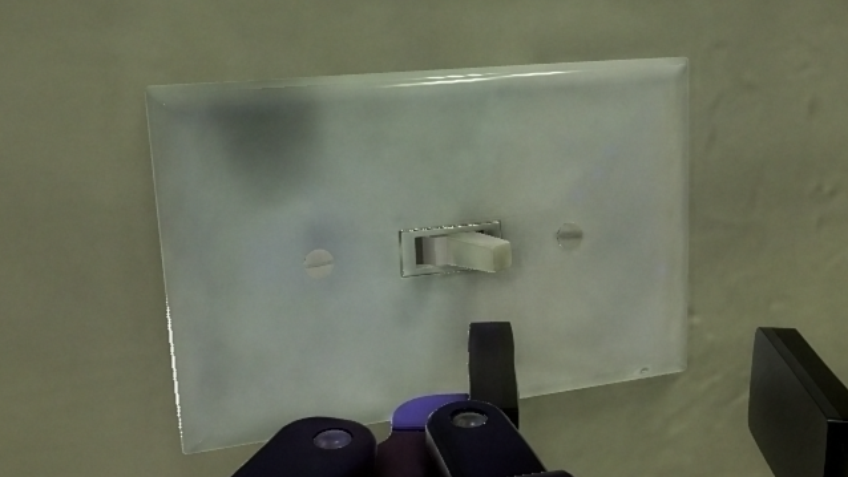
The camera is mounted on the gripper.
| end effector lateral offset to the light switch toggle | Left 3 centimetres. |
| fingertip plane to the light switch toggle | 3 centimetres. |
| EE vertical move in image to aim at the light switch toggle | Up. |
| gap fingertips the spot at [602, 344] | 5 centimetres. |
